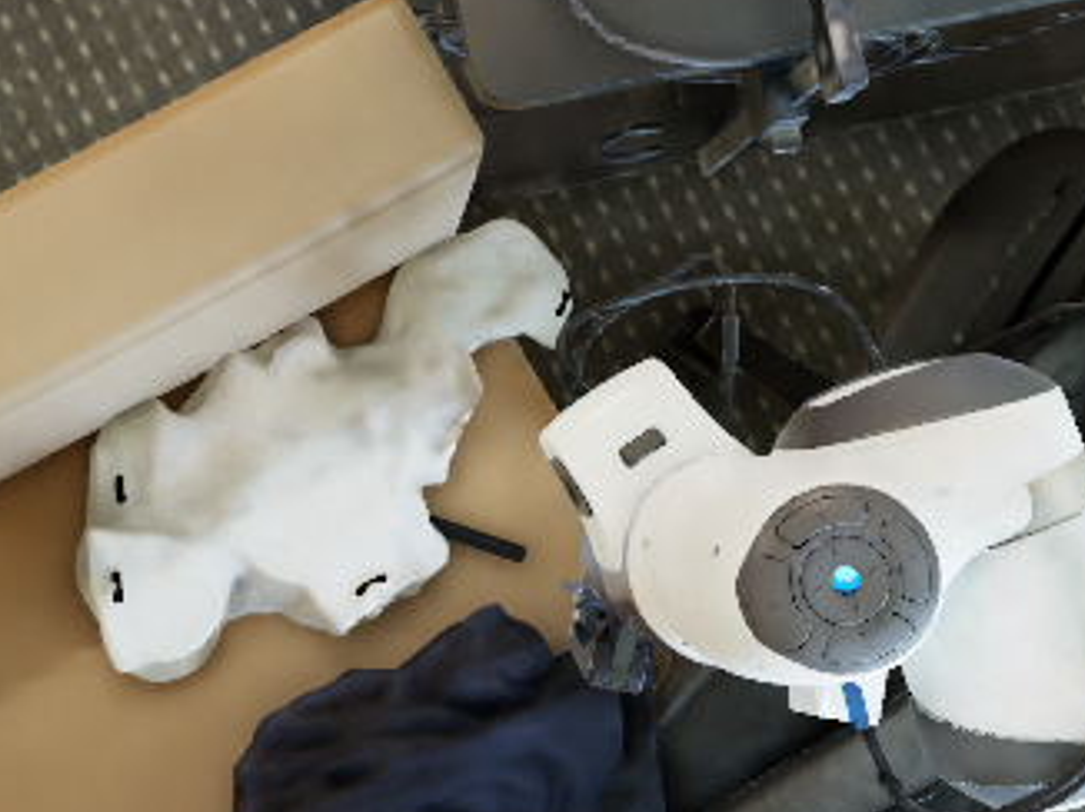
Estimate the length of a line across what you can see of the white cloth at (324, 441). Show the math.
Actual size ≈ 17.9 cm
Edge pixels: (269, 336), (405, 595)
Size in pixels = √((405 - 269)² + (595 - 336)²) = 293 px
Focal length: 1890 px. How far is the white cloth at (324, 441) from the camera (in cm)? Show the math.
Distance = focal length × actual size / size in pixels = 1890 × 17.9 / 293 = 115.5 cm
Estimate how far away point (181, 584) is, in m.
1.132
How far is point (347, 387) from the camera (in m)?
1.148
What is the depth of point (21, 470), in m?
1.198
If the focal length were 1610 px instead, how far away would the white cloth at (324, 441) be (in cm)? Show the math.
Distance = focal length × actual size / size in pixels = 1610 × 17.9 / 293 = 98.4 cm
